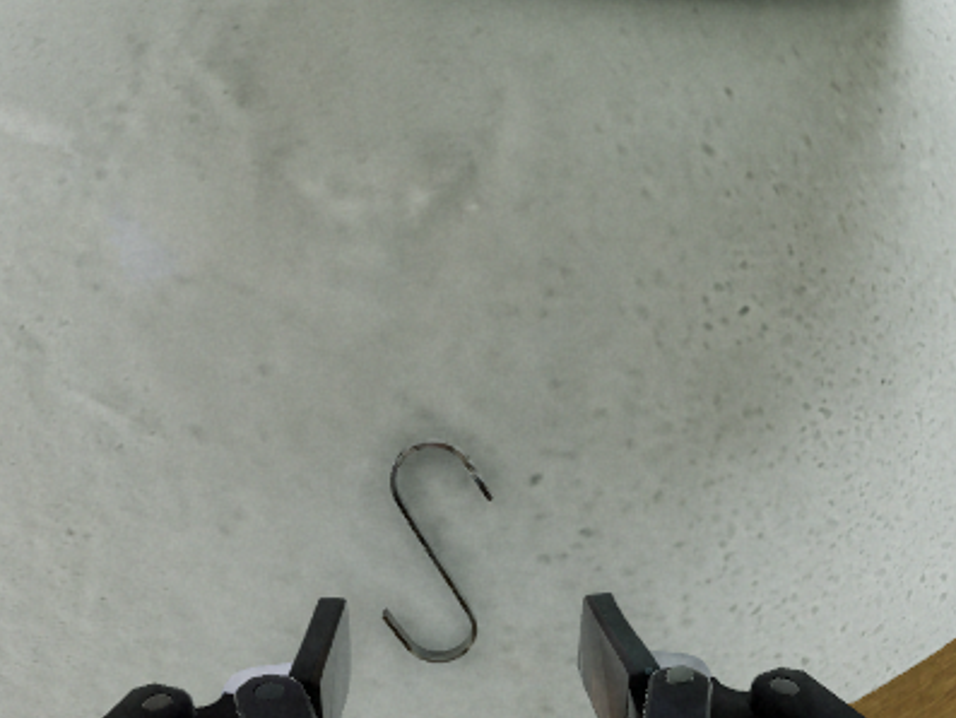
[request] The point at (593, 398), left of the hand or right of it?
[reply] right
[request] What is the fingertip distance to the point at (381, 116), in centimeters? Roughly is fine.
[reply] 14
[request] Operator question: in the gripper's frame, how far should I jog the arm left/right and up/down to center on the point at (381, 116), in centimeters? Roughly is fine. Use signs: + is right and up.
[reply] -2, 13
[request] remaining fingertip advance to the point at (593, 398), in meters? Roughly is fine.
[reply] 0.04
